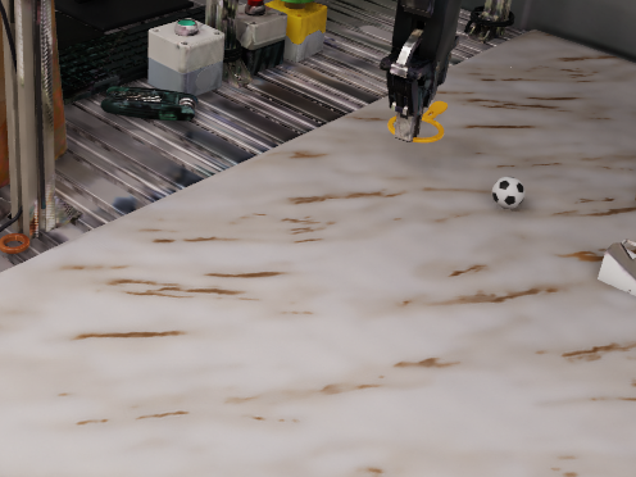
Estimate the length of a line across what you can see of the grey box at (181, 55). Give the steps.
Real size: about 9.3 cm
Opposite edges: (149, 55), (223, 57)
Size in the image = sqrt((223 - 149)^2 + (57 - 55)^2) = 74 px
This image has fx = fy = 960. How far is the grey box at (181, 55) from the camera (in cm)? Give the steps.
Distance from the camera = focal length * real size / size in the image = 960 * 9.3 / 74 = 120.6 cm
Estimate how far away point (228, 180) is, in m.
1.033
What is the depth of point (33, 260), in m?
0.881
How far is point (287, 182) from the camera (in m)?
1.037
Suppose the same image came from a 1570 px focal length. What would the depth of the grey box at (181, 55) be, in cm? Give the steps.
Distance from the camera = focal length * real size / size in the image = 1570 * 9.3 / 74 = 197.3 cm
